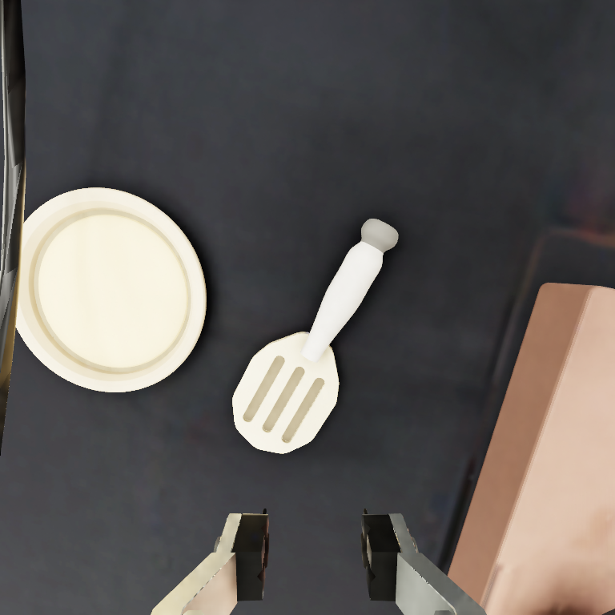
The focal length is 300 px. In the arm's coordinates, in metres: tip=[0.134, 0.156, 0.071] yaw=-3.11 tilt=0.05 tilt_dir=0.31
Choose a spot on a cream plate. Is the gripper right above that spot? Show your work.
Cream plate: at (94, 332)
Where the gripper would land: (317, 415)
Offset right in the image: about -0.150 m
Offset up in the image: about 0.055 m
Image right, in the arm's axes = (cos(yaw), sin(yaw)) = (cos(-3.11), sin(-3.11)) = (-1.000, -0.032)
Image up, in the arm's axes = (-sin(yaw), cos(yaw)) = (0.032, -1.000)
Move = offset right * image right + offset up * image up = -0.150 * (-1.000, -0.032) + 0.055 * (0.032, -1.000) = (0.152, -0.050) m
New position = tip + move = (0.134, 0.156) + (0.152, -0.050) = (0.286, 0.106) m
Length of the move = sqrt(0.152^2 + (-0.050)^2) = 0.160 m
Lined up (within 0.02 m)? 0.160 >= 0.02, so no
